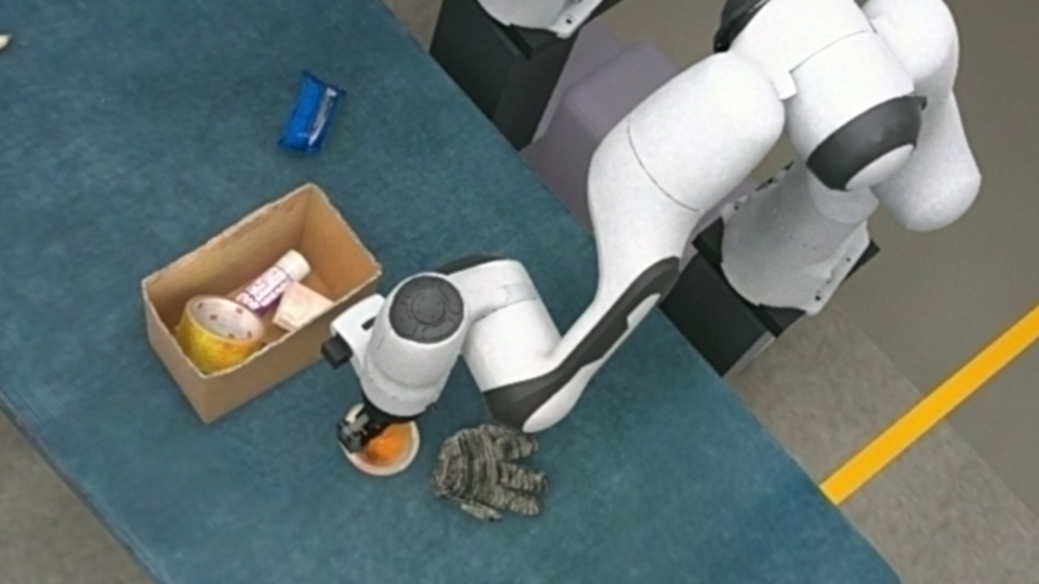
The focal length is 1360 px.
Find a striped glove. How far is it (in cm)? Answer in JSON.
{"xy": [469, 465], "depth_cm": 160.8}
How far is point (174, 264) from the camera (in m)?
1.450
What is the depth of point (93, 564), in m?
2.233
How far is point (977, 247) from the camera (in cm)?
287.6
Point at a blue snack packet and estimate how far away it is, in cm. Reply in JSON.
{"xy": [313, 120], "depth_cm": 167.9}
